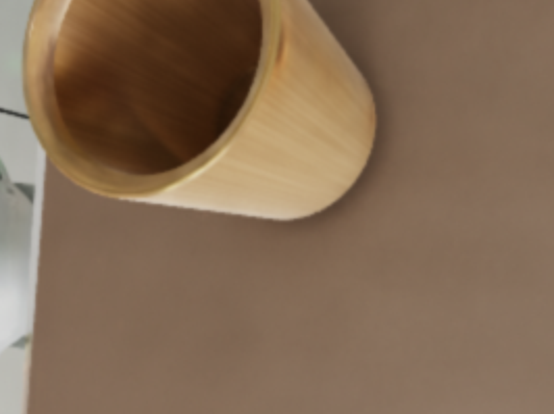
In three-dimensional space, how far apart are the brown wooden cup at (228, 88) and pixel (384, 194), in metres? Roughly is fine.

0.09

From where this photo was taken, how far away is pixel (213, 28), in metres? Roughly is fine.

0.23

Give me the range from the camera to the brown wooden cup at (228, 88). Answer in metres. Roughly is fine.

0.27

Find the distance between pixel (78, 275) and the camera. Answer in metres. Roughly is fine.

0.32

